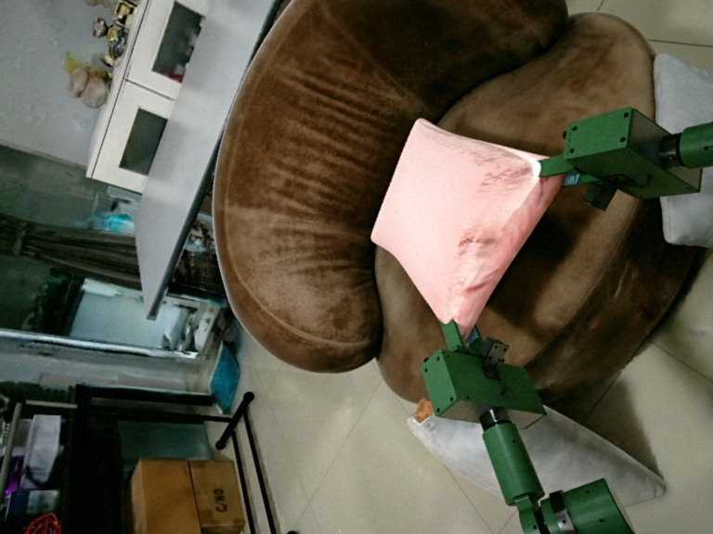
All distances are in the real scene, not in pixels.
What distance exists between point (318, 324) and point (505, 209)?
0.487m

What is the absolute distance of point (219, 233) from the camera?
1071 millimetres

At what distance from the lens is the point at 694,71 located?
2.252 ft

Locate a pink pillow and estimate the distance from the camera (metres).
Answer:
(454, 180), 0.703 metres

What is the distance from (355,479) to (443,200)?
1.223 meters

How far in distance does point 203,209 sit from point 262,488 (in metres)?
1.207

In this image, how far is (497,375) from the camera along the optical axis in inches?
23.94

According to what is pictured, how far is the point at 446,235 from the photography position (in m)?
0.683

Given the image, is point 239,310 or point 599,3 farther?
point 599,3

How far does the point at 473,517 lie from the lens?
121.4 cm

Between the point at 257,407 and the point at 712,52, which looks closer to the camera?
the point at 712,52

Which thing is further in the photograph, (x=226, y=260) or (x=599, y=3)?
(x=599, y=3)

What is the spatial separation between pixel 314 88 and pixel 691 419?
0.997 m

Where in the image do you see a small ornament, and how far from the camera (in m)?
(109, 58), 1.700 m

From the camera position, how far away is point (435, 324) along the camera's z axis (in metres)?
0.890

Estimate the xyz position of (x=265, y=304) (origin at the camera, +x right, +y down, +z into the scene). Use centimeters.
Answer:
(-18.7, 7.7, 97.7)

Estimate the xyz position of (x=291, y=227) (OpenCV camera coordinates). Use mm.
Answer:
(-146, -89, 1072)

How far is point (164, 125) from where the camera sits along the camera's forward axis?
1.818 metres

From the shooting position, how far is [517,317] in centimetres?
77.3
